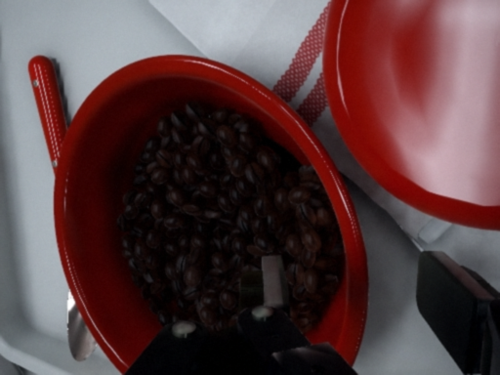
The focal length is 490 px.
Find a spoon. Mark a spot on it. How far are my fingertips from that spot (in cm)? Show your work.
Where the fingertips would meet: pixel (348, 279), depth: about 16.6 cm
Spoon: pixel (42, 77), depth: about 29.9 cm
Ahead = object depth - fingertip depth = 29.9 - 16.6 = 13.3 cm
Right of the fingertips: about -15.9 cm
Down from the fingertips: about -9.7 cm
Total distance = sqrt(ahead^2 + right^2 + down^2) = sqrt(13.3^2 + (-15.9)^2 + (-9.7)^2) = 22.9 cm
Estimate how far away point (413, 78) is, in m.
0.111
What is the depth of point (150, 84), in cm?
20.7
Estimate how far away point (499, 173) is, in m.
0.105
